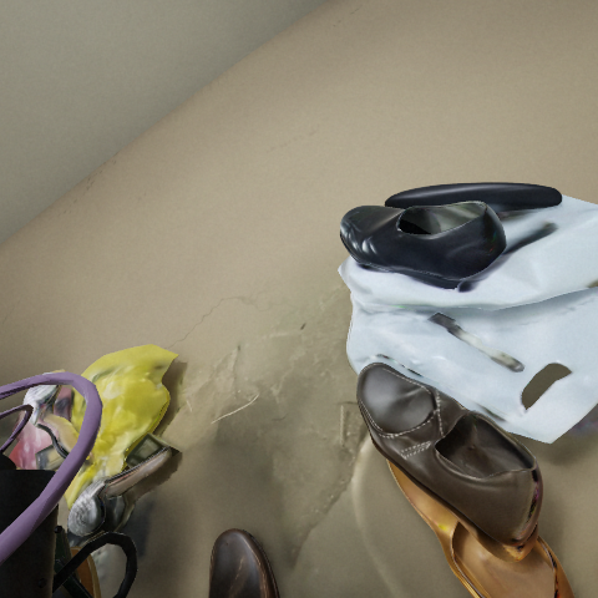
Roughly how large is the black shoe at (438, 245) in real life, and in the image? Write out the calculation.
Real size ≈ 21.1 cm
Opposite edges: (347, 250), (506, 243)
Size in pixels = √((506 - 347)² + (250 - 243)²) = 159 px
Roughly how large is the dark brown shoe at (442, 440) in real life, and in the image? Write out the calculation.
Real size ≈ 26.6 cm
Opposite edges: (363, 368), (538, 527)
Size in pixels = √((538 - 363)² + (527 - 368)²) = 236 px
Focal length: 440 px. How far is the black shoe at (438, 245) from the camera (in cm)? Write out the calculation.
Depth = focal length × real size / size in pixels = 440 × 21.1 / 159 = 58.4 cm
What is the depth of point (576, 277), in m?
0.498
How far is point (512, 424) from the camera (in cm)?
49.1
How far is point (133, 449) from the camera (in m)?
0.748
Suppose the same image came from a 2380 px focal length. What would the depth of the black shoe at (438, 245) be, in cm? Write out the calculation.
Depth = focal length × real size / size in pixels = 2380 × 21.1 / 159 = 315.8 cm
